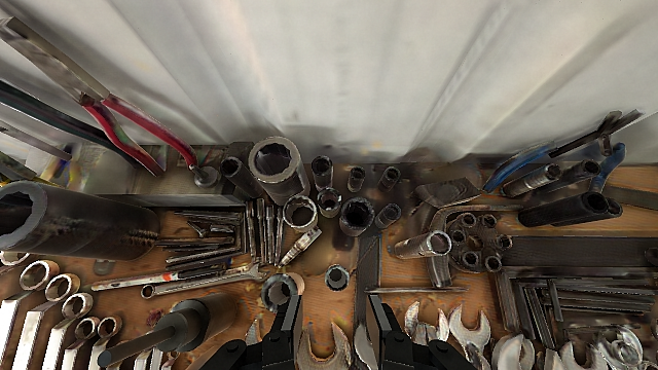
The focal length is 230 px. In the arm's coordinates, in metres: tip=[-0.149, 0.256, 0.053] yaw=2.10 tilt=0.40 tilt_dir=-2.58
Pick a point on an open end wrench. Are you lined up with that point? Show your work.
Open end wrench: at (472, 336)
Going straight down, the gripper lands at: (333, 294)
Error right in the picture ≈ 0.135 m
Error up in the picture ≈ -0.036 m
Picture right, in the arm's axes = (cos(yaw), sin(yaw)) = (cos(2.10), sin(2.10)) = (-0.505, 0.863)
Picture up, in the arm's axes = (-sin(yaw), cos(yaw)) = (-0.863, -0.505)
Move = error right × picture right + error up × picture up = 0.135 × (-0.505, 0.863) + (-0.036) × (-0.863, -0.505) = (-0.037, 0.135) m
Target = tip + move = (-0.149, 0.256) + (-0.037, 0.135) = (-0.186, 0.391) m
Distance to move = √((-0.037)² + 0.135²) = 0.140 m
Lined up (within 0.02 m)? 0.140 ≥ 0.02, so no
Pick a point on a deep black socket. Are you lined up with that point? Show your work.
Deep black socket: at (572, 211)
Going straight down, the gripper lands at: (333, 294)
Error right in the picture ≈ 0.215 m
Error up in the picture ≈ 0.077 m
Picture right, in the arm's axes = (cos(yaw), sin(yaw)) = (cos(2.10), sin(2.10)) = (-0.505, 0.863)
Picture up, in the arm's axes = (-sin(yaw), cos(yaw)) = (-0.863, -0.505)
Move = error right × picture right + error up × picture up = 0.215 × (-0.505, 0.863) + 0.077 × (-0.863, -0.505) = (-0.175, 0.147) m
Target = tip + move = (-0.149, 0.256) + (-0.175, 0.147) = (-0.324, 0.403) m
Distance to move = √((-0.175)² + 0.147²) = 0.229 m
Lined up (within 0.02 m)? 0.229 ≥ 0.02, so no
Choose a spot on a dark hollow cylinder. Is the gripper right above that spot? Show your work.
Dark hollow cylinder: at (40, 207)
Going straight down, the gripper lands at: (333, 294)
Error right in the picture ≈ -0.212 m
Error up in the picture ≈ 0.069 m
Picture right, in the arm's axes = (cos(yaw), sin(yaw)) = (cos(2.10), sin(2.10)) = (-0.505, 0.863)
Picture up, in the arm's axes = (-sin(yaw), cos(yaw)) = (-0.863, -0.505)
Move = error right × picture right + error up × picture up = -0.212 × (-0.505, 0.863) + 0.069 × (-0.863, -0.505) = (0.048, -0.218) m
Target = tip + move = (-0.149, 0.256) + (0.048, -0.218) = (-0.101, 0.038) m
Distance to move = √(0.048² + (-0.218)²) = 0.223 m
Lined up (within 0.02 m)? 0.223 ≥ 0.02, so no
